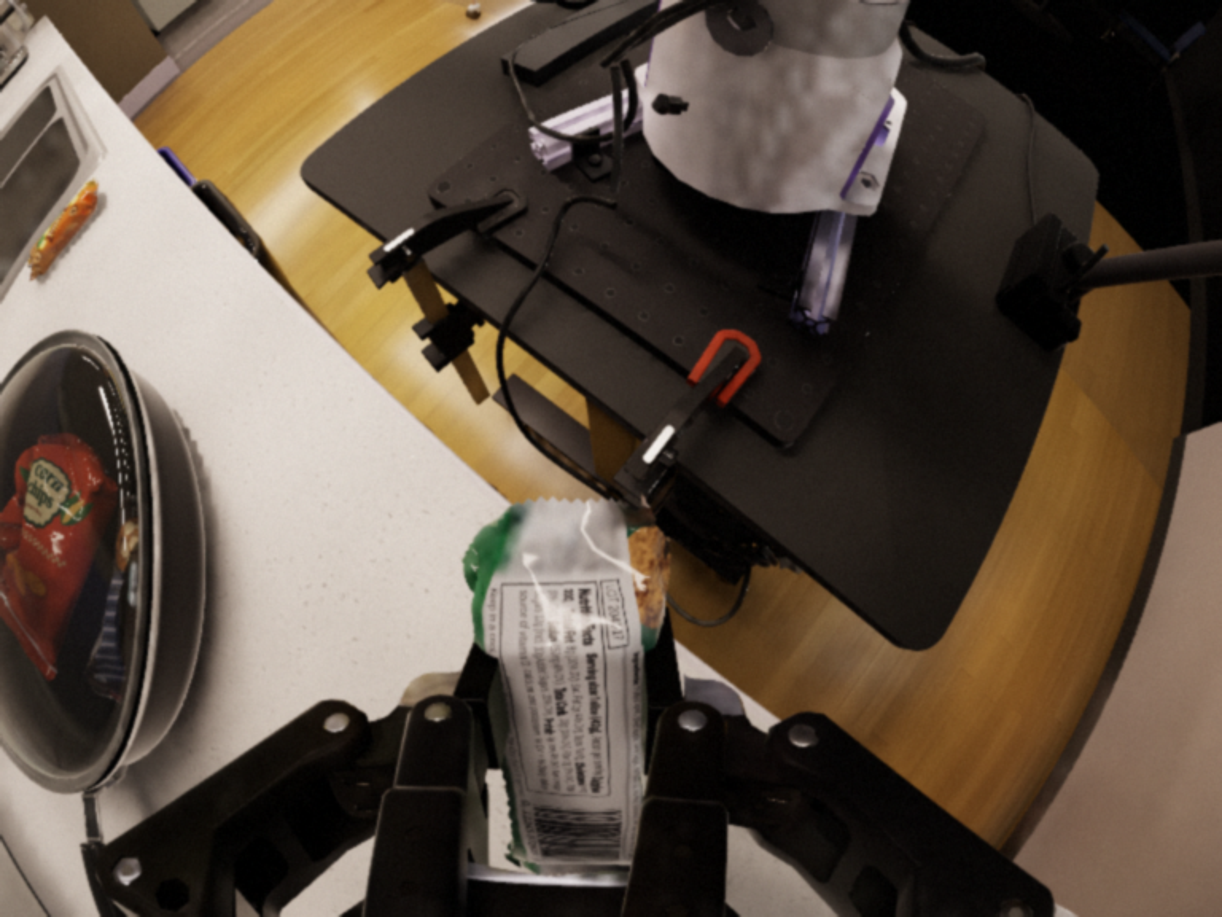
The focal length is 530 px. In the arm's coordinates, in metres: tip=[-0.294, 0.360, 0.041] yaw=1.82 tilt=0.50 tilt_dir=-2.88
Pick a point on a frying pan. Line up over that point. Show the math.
Frying pan: at (158, 425)
Spot straight below the gripper: (594, 614)
Error right in the image ≈ -0.230 m
Error up in the image ≈ 0.078 m
Image right, in the arm's axes = (cos(yaw), sin(yaw)) = (cos(1.82), sin(1.82)) = (-0.247, 0.969)
Image up, in the arm's axes = (-sin(yaw), cos(yaw)) = (-0.969, -0.247)
Move = error right · image right + error up · image up = -0.230 · (-0.247, 0.969) + 0.078 · (-0.969, -0.247) = (-0.019, -0.242) m
Target = tip + move = (-0.294, 0.360) + (-0.019, -0.242) = (-0.313, 0.118) m
Distance to move = √((-0.019)² + (-0.242)²) = 0.243 m
Already lined up (within 0.02 m)? 0.243 ≥ 0.02, so no
